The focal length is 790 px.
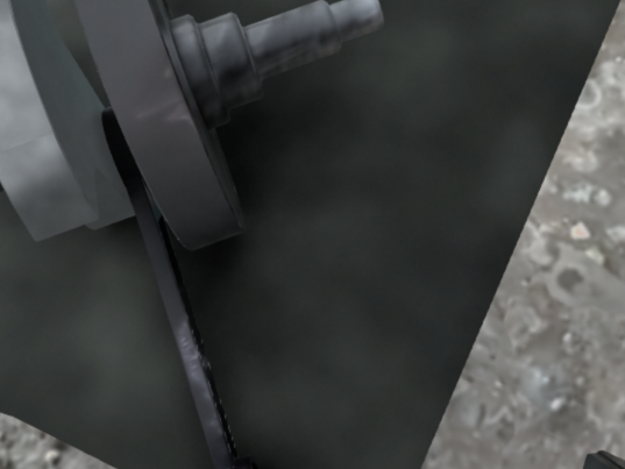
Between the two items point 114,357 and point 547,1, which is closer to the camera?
point 114,357

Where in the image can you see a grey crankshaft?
(6, 144)

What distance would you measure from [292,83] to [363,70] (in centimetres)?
2.6

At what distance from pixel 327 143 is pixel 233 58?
0.065m

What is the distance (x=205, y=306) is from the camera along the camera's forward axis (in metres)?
0.265

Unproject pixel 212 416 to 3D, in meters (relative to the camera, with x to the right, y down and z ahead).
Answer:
(-0.029, 0.053, 0.233)

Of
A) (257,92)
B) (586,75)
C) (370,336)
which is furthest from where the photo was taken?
(586,75)

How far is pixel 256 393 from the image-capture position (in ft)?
0.851

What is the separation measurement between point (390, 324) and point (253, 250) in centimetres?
5.3

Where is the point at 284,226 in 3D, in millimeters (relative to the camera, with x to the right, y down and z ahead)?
(-10, -3, 272)

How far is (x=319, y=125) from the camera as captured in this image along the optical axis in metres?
0.283

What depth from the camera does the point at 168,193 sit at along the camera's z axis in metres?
0.202

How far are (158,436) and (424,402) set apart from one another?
8.5cm

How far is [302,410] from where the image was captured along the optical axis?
0.258 meters

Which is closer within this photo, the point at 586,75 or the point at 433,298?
the point at 433,298

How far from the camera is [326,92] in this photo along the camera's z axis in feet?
0.942

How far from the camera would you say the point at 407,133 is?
0.916 ft

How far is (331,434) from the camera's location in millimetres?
253
